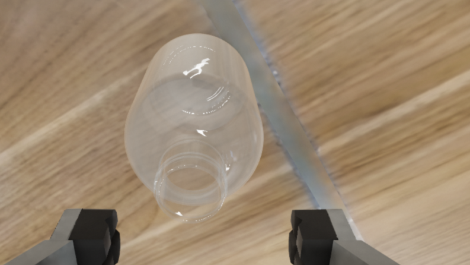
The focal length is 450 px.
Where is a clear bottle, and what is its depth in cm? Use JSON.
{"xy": [204, 156], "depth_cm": 15.9}
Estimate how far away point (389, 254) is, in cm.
34.9
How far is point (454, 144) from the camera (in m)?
0.304
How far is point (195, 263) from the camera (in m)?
0.352
